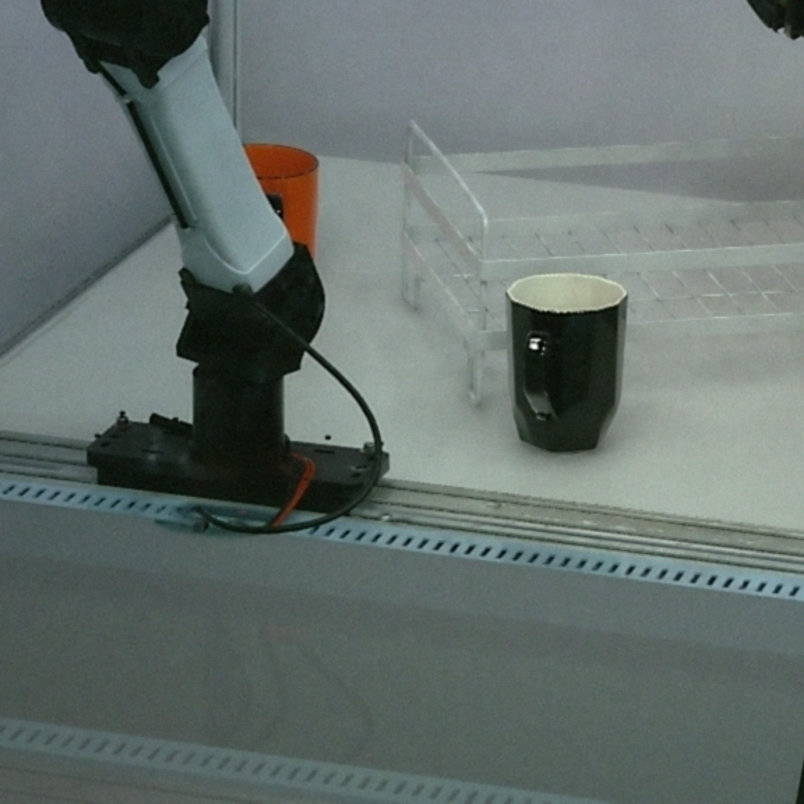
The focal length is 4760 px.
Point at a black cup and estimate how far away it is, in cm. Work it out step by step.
Location: (584, 335)
Edges: (566, 273), (566, 454)
Span in pixels = 454 − 273 = 181 px
True span ≈ 13.2 cm
Distance = focal length × true span / span in pixels = 4760 × 13.2 / 181 = 347.1 cm
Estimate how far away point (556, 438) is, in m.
3.338
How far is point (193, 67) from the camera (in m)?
3.099
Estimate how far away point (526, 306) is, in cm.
330.6
